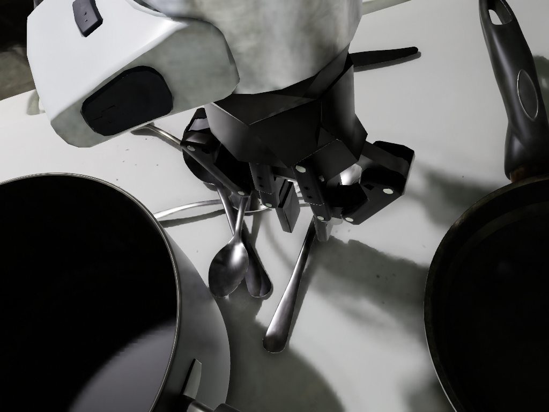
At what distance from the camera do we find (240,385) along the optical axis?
33.4 centimetres

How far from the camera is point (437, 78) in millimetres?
432

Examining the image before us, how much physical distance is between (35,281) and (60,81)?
247mm

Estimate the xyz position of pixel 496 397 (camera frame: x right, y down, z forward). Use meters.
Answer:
(0.133, 0.114, 0.303)

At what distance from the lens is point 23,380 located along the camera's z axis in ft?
1.171

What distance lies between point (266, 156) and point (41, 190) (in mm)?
158

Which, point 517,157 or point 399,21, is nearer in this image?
point 517,157

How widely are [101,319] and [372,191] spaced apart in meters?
0.225

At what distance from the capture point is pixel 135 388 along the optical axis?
13.43 inches

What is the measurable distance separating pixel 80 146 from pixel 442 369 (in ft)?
0.730

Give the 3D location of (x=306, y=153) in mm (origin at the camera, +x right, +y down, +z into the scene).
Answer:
(15, -24, 233)

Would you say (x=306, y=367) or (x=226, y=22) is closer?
(x=226, y=22)

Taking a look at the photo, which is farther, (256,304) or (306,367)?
(256,304)

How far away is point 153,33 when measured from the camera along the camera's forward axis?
0.520 ft

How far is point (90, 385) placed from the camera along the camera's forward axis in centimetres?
34.7

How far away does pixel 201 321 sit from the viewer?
26.9cm

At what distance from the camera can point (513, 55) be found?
35.2cm
